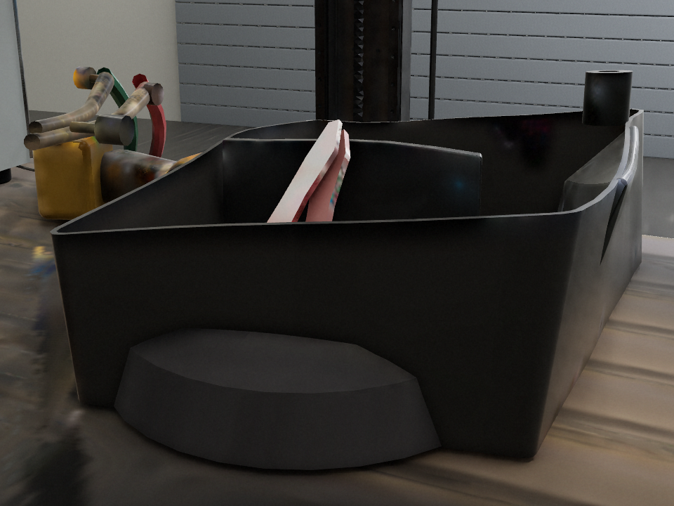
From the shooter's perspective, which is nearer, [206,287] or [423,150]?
[206,287]

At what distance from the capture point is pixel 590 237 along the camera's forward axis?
1.105ft

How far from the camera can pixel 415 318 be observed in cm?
33.8

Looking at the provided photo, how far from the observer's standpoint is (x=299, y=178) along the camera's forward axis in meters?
0.460

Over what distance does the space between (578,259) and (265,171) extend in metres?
0.215

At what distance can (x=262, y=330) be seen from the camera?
356 millimetres

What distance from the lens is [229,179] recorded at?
51.1 centimetres

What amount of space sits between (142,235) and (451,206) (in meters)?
0.169

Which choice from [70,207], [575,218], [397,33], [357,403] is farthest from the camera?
[397,33]

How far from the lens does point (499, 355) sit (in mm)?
333

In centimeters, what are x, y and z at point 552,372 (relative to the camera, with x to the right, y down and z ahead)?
(7.8, 4.3, 33.8)

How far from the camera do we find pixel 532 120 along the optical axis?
23.35 inches

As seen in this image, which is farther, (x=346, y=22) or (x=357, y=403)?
(x=346, y=22)

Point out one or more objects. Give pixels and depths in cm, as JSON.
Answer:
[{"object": "black tray", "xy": [408, 325], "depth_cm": 34.0}]

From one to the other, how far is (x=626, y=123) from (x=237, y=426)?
28.7 centimetres

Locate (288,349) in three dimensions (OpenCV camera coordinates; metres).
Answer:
(-0.018, 0.036, 0.346)

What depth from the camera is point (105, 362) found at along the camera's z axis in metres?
0.379

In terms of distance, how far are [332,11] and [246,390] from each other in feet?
3.759
